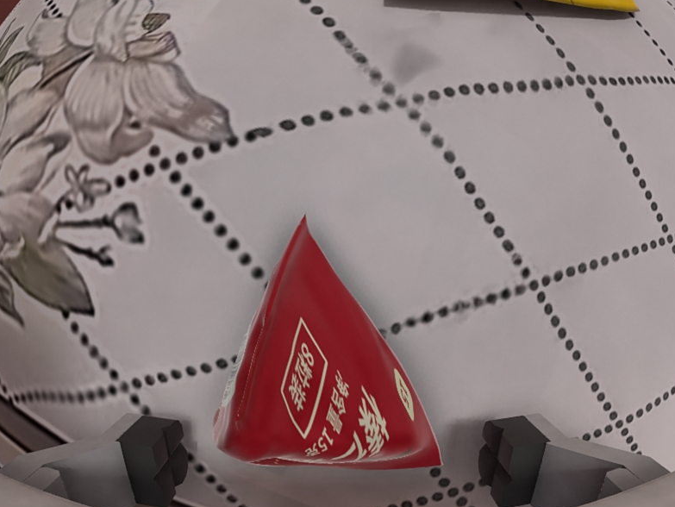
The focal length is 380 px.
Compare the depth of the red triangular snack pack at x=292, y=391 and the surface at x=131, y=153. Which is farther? surface at x=131, y=153
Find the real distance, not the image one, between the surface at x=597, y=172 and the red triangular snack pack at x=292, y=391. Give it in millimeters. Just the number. 108
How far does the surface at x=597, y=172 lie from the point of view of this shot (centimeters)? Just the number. 9.7
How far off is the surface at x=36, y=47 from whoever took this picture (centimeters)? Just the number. 8.7
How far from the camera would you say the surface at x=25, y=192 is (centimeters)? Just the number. 9.0
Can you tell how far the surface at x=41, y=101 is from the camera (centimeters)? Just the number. 8.7
